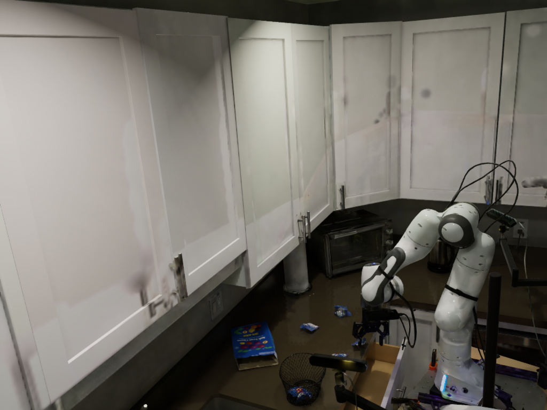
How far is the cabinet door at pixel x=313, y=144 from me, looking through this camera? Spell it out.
Two hundred seventeen centimetres.
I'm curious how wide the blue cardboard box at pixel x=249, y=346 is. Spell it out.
Eighteen centimetres.
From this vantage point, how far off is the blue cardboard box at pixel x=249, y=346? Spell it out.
Two hundred one centimetres.
